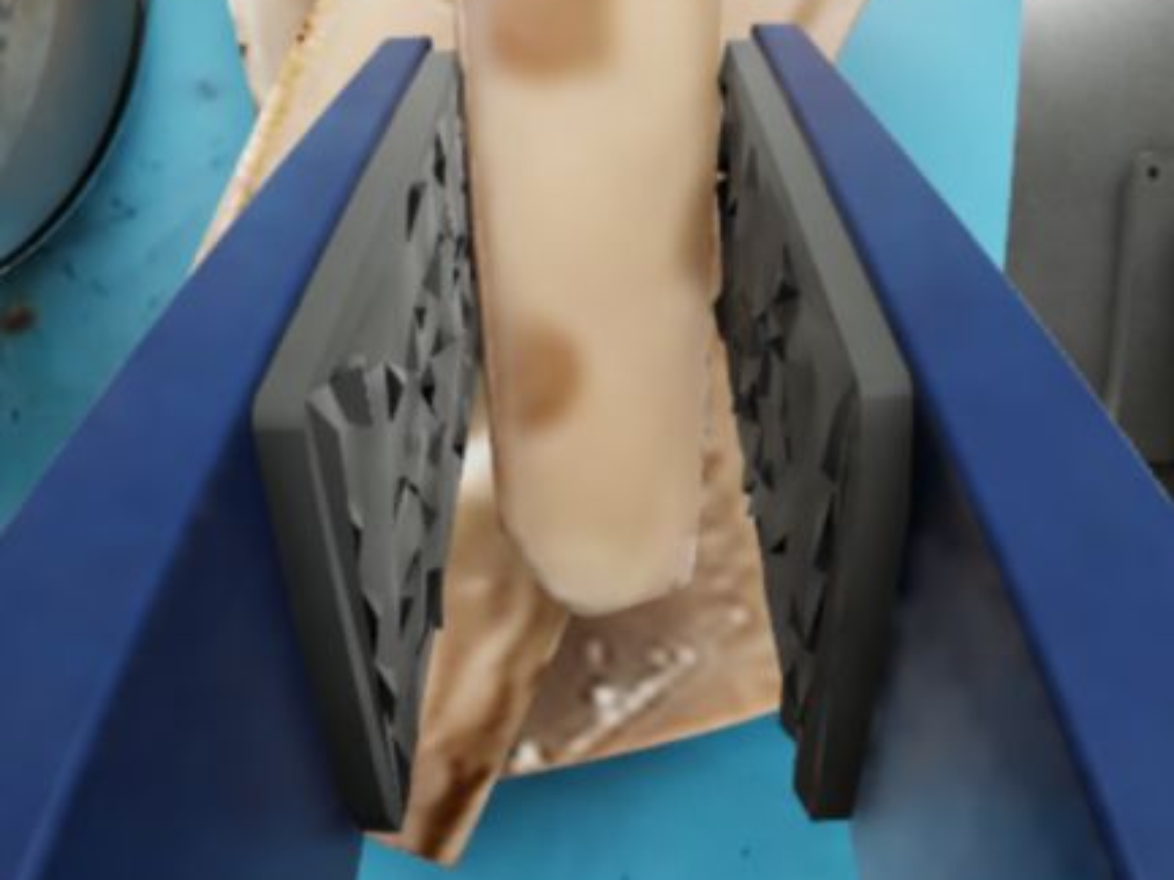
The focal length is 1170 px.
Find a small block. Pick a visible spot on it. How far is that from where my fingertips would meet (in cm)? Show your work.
Where the fingertips would meet: pixel (597, 195), depth ≈ 9.1 cm
Small block: pixel (591, 85), depth ≈ 8.3 cm
Ahead = object depth - fingertip depth = 8.3 - 9.1 = -0.8 cm
Right of the fingertips ≈ 0.0 cm
Down from the fingertips ≈ -0.7 cm
Straight-line distance = sqrt(ahead^2 + right^2 + down^2) = sqrt((-0.8)^2 + 0.0^2 + (-0.7)^2) = 1.1 cm
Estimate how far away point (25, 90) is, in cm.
15.1
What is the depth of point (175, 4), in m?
0.191
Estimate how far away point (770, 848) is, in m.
0.207
